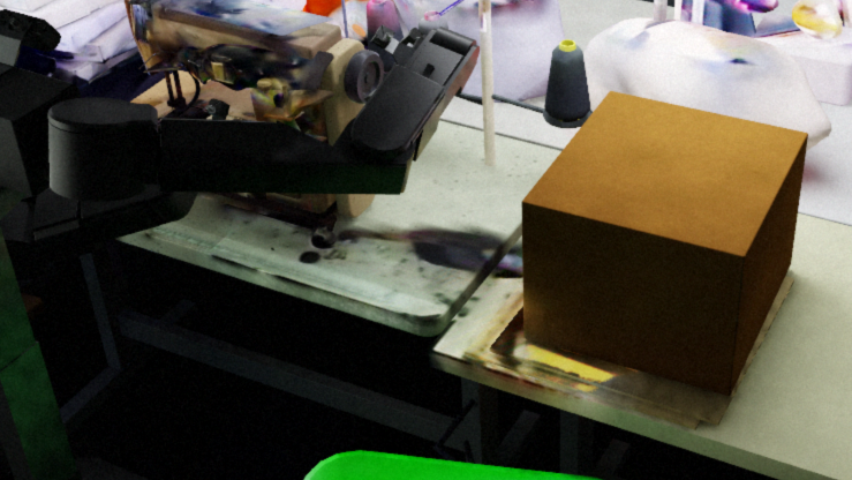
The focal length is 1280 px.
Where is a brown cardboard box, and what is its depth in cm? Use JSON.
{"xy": [664, 203], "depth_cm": 191.4}
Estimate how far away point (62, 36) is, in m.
2.59
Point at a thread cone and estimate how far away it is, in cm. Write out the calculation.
Pixel: (571, 62)
Opposite edges: (567, 39), (567, 122)
Apparent size = 122 − 39 = 83 px
Physical size ≈ 14.7 cm
Distance = focal length × physical size ÷ apparent size = 1280 × 14.7 ÷ 83 = 226.7 cm
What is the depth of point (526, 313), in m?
2.03
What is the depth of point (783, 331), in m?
2.11
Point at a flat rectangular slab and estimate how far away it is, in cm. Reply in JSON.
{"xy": [660, 391], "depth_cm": 197.0}
